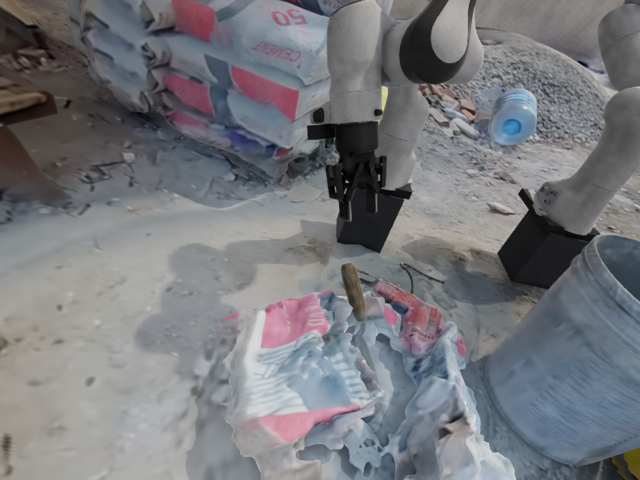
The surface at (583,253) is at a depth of 27.0 inches.
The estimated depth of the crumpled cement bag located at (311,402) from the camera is 22.4 inches.
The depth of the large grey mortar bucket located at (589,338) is 24.6 inches.
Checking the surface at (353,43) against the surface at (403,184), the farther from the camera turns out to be the surface at (403,184).
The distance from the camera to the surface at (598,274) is 24.4 inches.
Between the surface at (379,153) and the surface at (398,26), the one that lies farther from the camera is the surface at (379,153).
